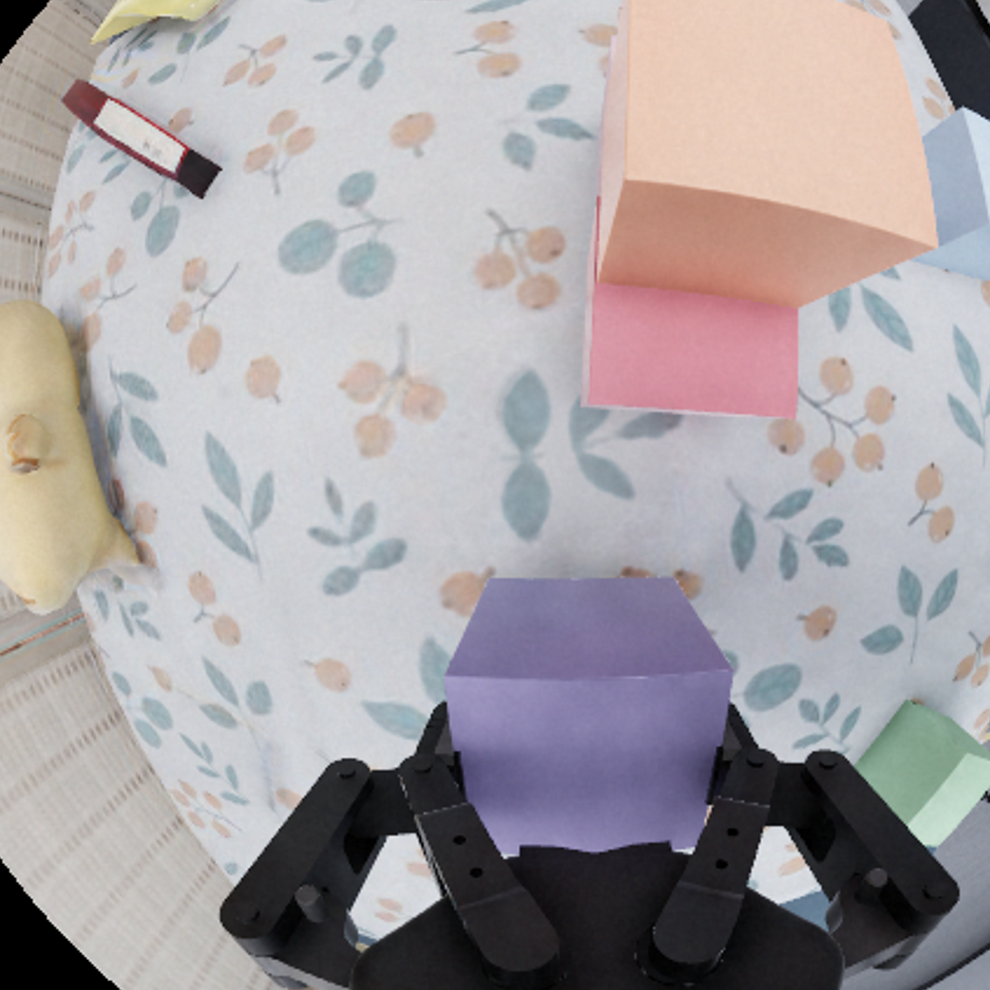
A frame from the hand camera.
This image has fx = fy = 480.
fingertip-to-yellow plush toy at pixel (62, 537) distance ... 27.9 cm
sideways and up-down gripper shift to the dark red slab at pixel (157, 155) ... 25.4 cm left, 26.3 cm up
fingertip advance needed to reach the dark red slab at pixel (157, 155) ... 5.5 cm
TCP lateral offset to the pink cube at pixel (665, 347) ... 2.5 cm right
TCP vertical move in camera frame for the pink cube at pixel (665, 347) ... Up
forward distance from the gripper tips along the tool axis to the pink cube at pixel (665, 347) ... 1.4 cm
